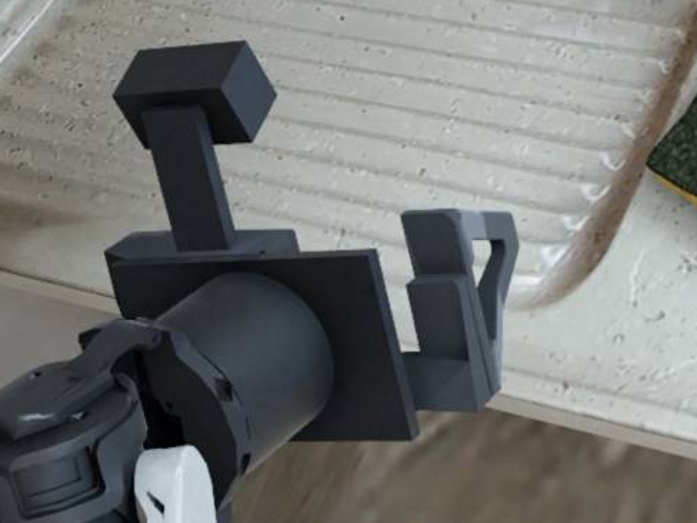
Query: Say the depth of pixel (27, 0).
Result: 1.61 m.
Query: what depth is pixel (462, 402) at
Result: 0.93 m.
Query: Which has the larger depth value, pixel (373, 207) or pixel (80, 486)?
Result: Pixel (373, 207).
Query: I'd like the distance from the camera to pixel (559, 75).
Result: 1.41 m.
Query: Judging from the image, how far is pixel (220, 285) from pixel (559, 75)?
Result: 0.52 m.
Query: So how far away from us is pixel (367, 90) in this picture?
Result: 1.46 m.
